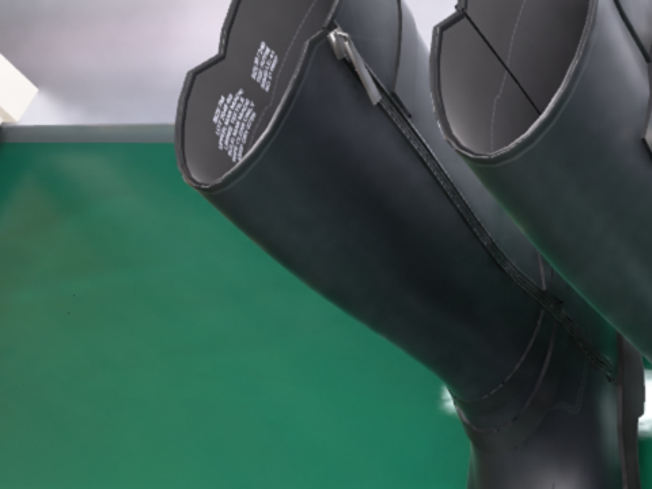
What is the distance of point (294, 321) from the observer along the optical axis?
32.21 inches

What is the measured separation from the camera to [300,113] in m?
0.403

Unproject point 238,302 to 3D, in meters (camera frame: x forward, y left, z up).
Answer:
(0.862, 0.066, -0.043)

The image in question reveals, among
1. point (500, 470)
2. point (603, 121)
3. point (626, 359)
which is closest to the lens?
point (603, 121)

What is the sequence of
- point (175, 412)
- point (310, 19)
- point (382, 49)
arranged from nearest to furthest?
1. point (382, 49)
2. point (310, 19)
3. point (175, 412)

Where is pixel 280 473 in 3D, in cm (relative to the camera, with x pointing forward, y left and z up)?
(74.3, 2.9, -14.8)

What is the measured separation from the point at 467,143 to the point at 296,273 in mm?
104

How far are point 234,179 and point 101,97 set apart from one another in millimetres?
746

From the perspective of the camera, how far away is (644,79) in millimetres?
374

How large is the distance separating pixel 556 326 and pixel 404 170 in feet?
0.484

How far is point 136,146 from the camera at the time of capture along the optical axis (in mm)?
1065

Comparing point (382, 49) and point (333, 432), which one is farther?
point (333, 432)

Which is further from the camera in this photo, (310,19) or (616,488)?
(616,488)

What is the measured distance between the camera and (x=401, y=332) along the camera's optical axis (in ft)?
1.574

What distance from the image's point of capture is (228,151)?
0.446 m

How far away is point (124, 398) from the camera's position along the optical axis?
86.9 cm

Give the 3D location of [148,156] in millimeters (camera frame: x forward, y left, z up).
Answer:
(1043, 160, 79)

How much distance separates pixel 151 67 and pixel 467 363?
656 mm

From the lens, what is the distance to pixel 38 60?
1.223 m

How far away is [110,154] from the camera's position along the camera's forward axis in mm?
1081

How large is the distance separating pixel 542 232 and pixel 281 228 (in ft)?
0.334

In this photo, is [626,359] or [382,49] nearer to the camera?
[382,49]

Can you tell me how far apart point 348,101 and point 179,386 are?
18.12 inches
